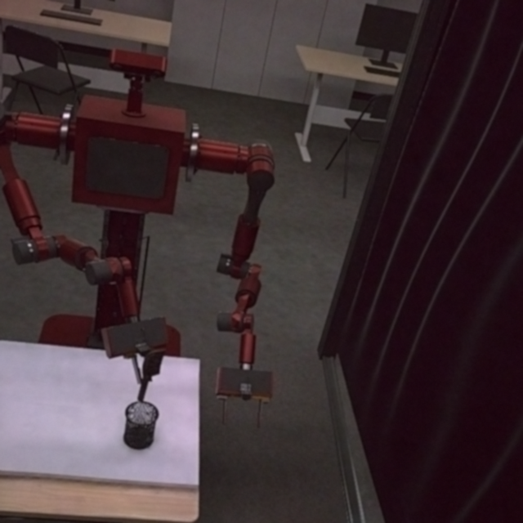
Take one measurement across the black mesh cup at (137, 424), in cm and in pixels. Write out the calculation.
Real size ≈ 8.1 cm
Edges: (125, 424), (155, 426)
Size in the image = √((155 - 125)² + (426 - 424)²) = 30 px
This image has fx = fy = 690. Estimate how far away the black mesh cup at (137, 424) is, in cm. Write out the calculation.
Depth = focal length · real size / size in the image = 690 · 8.1 / 30 = 186.3 cm
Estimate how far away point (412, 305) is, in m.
2.532
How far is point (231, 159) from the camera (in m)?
2.081
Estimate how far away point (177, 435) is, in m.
1.953
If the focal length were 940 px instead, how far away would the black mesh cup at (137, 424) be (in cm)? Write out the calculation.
Depth = focal length · real size / size in the image = 940 · 8.1 / 30 = 253.8 cm
